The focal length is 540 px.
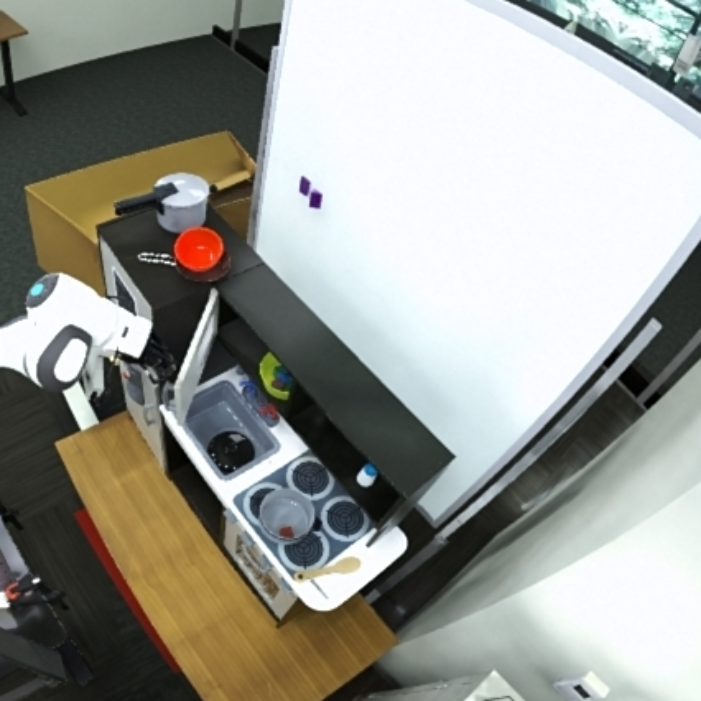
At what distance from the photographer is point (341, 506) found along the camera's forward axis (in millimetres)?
1287

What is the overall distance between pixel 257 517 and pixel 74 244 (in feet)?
3.458

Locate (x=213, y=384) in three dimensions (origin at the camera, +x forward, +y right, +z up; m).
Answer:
(1.414, -0.364, -0.093)

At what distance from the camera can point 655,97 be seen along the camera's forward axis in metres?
0.597

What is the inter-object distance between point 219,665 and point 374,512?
32.59 inches

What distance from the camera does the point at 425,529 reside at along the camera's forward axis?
222.6cm

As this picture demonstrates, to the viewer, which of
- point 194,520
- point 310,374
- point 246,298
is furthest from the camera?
point 194,520

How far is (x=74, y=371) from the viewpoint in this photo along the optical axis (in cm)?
76.6

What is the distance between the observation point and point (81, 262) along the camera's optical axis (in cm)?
161.7

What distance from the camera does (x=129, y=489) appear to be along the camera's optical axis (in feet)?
5.534

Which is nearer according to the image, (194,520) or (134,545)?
(134,545)

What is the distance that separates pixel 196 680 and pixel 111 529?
1.837ft

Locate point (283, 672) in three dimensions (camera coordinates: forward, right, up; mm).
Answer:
(1448, -179, -981)

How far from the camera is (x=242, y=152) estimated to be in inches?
76.43

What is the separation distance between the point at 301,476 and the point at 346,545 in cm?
20.5

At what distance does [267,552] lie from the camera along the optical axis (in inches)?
46.19

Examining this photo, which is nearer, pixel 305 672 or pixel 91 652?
pixel 305 672

